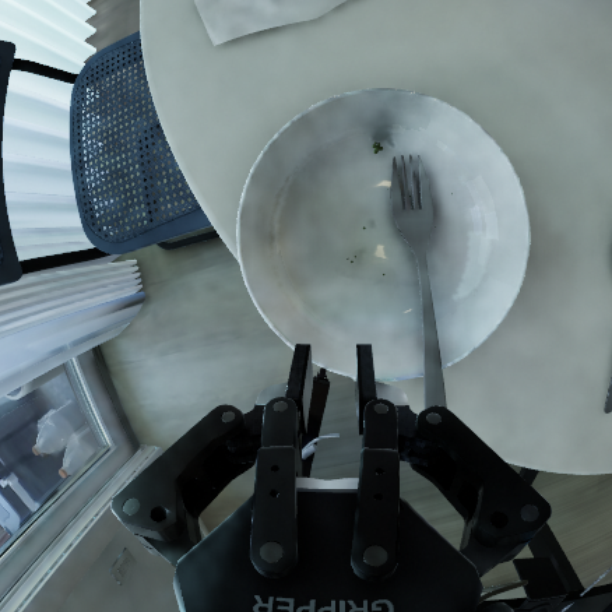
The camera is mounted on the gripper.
**Question:** Work out how much the end effector should move sideways and vertically to point at the point at (319, 175).
**Answer:** Left: 13 mm, up: 68 mm

**Question:** Along the gripper's axis, how far is the point at (264, 266) ahead of the jaws?
**Answer:** 75 mm

**Question:** Could you tell me how far to the left or right the point at (264, 266) is from the fingers?
**Answer:** Left: 46 mm

